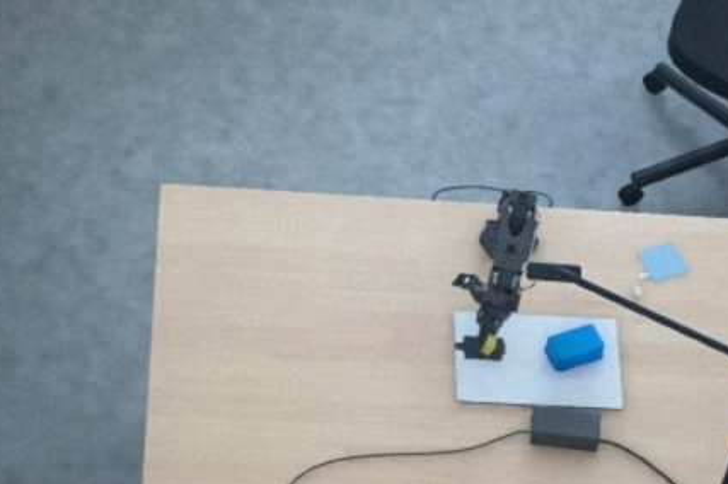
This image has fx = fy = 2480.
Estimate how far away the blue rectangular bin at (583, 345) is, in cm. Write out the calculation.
Actual size ≈ 10.3 cm
Edges: (547, 356), (601, 339)
Size in pixels = sqrt((601 - 547)^2 + (356 - 339)^2) = 57 px
Depth = focal length * actual size / size in pixels = 2480 * 10.3 / 57 = 448.1 cm
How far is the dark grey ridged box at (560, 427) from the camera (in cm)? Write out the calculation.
Actual size ≈ 12.4 cm
Edges: (530, 424), (599, 432)
Size in pixels = sqrt((599 - 530)^2 + (432 - 424)^2) = 69 px
Depth = focal length * actual size / size in pixels = 2480 * 12.4 / 69 = 445.7 cm
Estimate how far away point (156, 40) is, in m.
5.840
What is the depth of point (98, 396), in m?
5.236
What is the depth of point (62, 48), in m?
5.786
